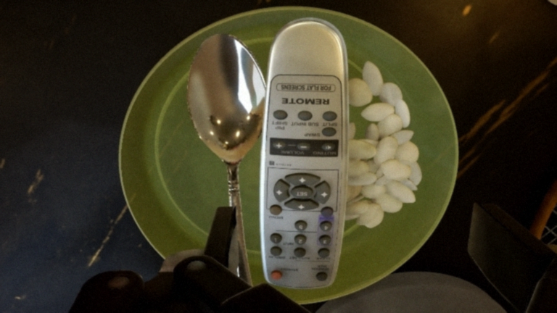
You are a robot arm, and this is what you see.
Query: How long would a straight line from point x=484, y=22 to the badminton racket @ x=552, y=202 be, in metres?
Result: About 0.119 m.
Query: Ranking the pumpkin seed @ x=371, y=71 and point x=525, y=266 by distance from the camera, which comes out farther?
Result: The farther one is the pumpkin seed @ x=371, y=71.
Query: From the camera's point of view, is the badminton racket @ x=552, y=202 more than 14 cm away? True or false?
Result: True
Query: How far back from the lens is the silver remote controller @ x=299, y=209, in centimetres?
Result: I'd estimate 23.5 cm.
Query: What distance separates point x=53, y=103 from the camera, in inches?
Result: Its depth is about 9.4 in.
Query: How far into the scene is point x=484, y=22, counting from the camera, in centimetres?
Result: 22.3 cm from the camera.
